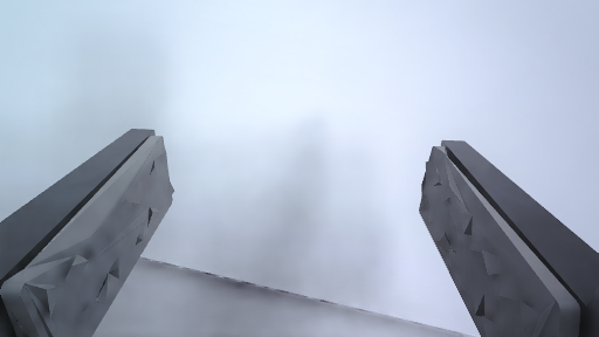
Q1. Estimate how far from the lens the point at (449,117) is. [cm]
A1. 12.8

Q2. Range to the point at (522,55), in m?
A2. 0.128

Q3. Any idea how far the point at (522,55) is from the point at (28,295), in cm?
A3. 15.0

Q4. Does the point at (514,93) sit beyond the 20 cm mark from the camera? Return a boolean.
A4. False

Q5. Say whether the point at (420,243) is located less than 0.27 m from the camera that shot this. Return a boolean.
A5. True

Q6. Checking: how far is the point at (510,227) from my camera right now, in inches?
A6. 1.8

